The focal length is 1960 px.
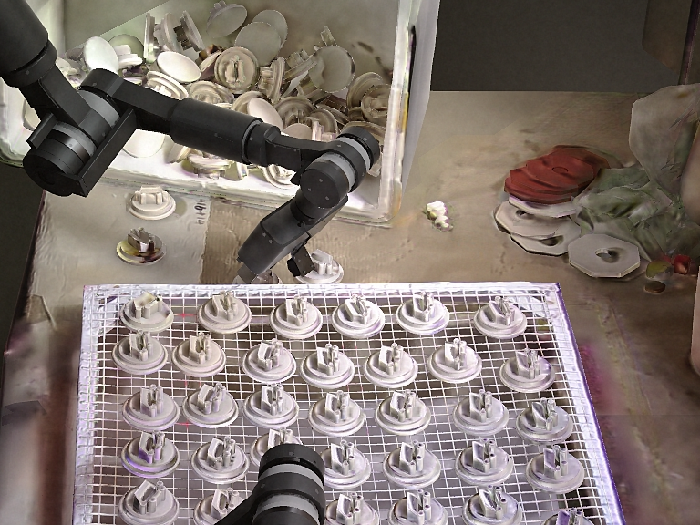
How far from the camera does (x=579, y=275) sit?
265.2 centimetres

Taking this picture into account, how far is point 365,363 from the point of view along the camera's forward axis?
7.839ft

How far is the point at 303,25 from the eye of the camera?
9.496ft

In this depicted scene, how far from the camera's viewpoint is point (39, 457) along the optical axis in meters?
2.308

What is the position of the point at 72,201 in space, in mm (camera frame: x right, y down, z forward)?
(-388, -85, 2739)

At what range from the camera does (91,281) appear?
2.589m

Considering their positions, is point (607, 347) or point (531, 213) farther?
point (531, 213)

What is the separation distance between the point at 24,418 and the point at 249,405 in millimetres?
283

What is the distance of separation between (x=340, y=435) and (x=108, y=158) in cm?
45.6

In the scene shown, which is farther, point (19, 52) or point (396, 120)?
point (396, 120)

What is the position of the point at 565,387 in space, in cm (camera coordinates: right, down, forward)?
(26.0, 15.1, 235.9)

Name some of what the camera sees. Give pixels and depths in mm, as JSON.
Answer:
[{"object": "white disc", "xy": [154, 203], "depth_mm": 2721}, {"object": "white wire tray", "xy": [540, 304], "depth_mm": 2497}]

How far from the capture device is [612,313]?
101.91 inches

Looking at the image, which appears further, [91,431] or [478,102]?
[478,102]

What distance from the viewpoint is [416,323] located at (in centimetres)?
243.7

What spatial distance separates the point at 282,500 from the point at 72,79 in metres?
1.370

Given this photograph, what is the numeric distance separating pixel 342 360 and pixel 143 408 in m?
0.262

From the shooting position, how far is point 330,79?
2.800m
